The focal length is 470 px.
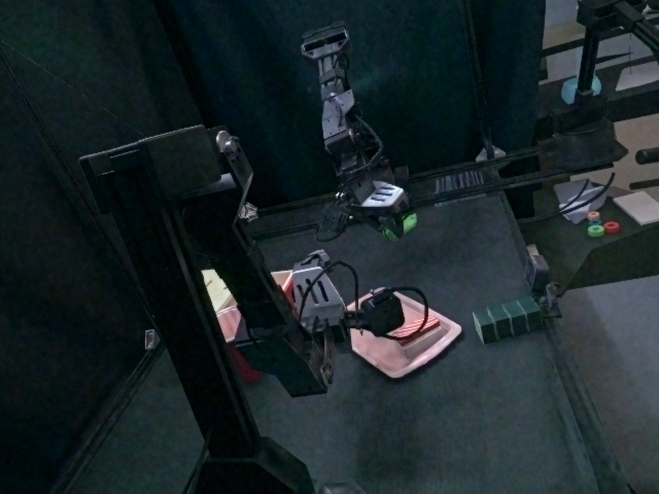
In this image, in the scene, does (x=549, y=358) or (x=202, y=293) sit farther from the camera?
(x=549, y=358)

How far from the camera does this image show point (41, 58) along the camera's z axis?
0.846m

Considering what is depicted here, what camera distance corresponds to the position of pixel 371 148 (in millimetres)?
1183

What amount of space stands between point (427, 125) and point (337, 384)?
0.845 metres

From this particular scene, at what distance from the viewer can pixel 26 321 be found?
2.362 feet

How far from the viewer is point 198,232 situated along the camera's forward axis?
410 millimetres

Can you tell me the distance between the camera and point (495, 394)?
63.0 centimetres

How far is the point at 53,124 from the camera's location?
842 millimetres

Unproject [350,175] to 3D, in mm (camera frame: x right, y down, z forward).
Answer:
(36, -123, 811)

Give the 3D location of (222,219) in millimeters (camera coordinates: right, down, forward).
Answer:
(-89, -23, 396)

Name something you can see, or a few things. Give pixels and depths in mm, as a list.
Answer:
- dark green block [535,312]: 691 mm
- white block [436,337]: 742 mm

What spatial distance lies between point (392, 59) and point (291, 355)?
99.4 centimetres

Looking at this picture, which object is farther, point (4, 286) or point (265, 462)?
point (4, 286)

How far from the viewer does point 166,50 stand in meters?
1.253

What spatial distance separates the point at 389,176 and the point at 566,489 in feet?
2.739

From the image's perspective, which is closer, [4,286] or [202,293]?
[202,293]

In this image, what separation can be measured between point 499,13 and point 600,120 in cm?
36.5

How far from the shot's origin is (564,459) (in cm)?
52.6
